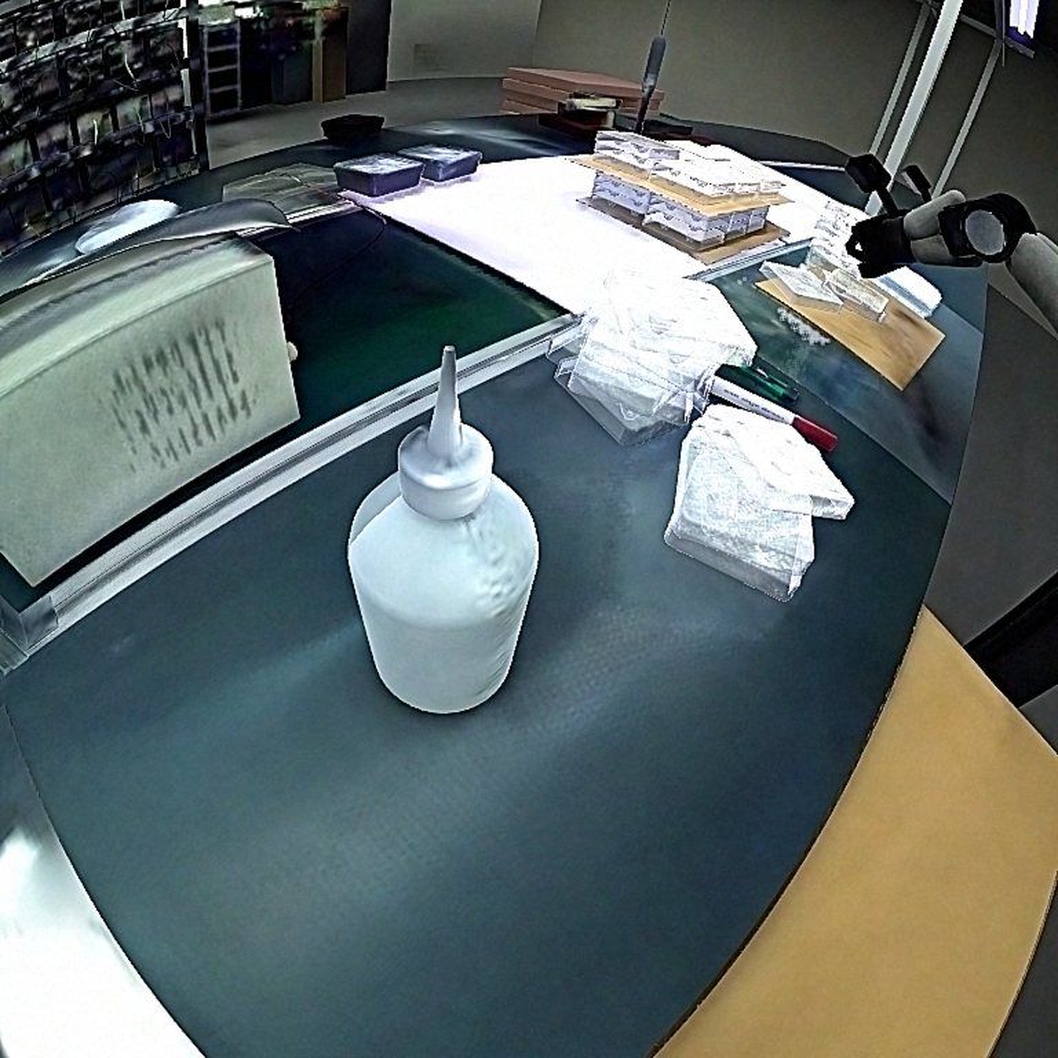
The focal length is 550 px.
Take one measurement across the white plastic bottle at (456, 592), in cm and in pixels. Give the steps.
True size ≈ 6.8 cm
Edge pixels: (355, 591), (530, 594)
Size in pixels = √((530 - 355)² + (594 - 591)²) = 175 px
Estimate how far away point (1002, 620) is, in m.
0.623
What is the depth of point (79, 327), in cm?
22.7
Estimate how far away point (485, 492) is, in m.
0.185
